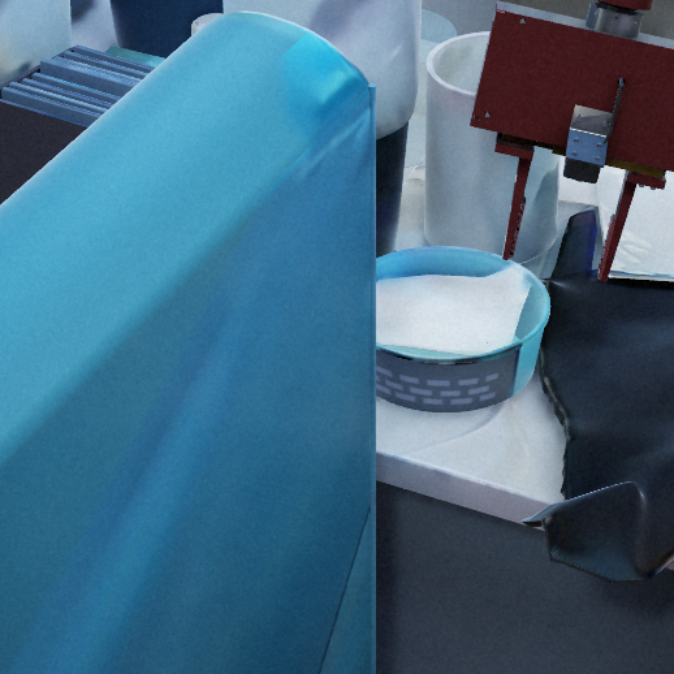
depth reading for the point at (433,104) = 2.28 m
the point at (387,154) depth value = 2.27 m
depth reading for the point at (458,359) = 2.13 m
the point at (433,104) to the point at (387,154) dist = 0.05 m
